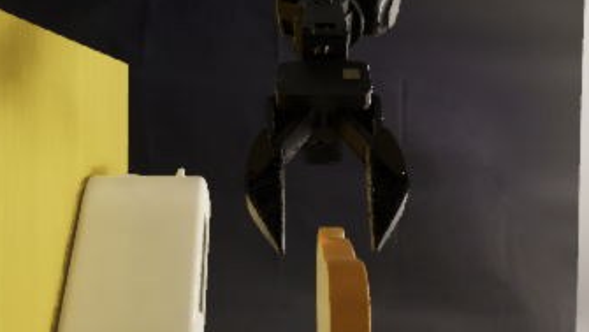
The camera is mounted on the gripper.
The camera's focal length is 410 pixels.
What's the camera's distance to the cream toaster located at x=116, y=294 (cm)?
52.9 centimeters
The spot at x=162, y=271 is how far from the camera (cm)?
54.4 centimeters
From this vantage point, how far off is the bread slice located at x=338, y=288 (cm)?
15.9 centimeters
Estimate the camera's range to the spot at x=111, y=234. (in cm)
55.2 centimeters
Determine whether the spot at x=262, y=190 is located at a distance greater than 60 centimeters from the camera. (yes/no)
No
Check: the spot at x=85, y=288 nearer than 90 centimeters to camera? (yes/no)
Yes
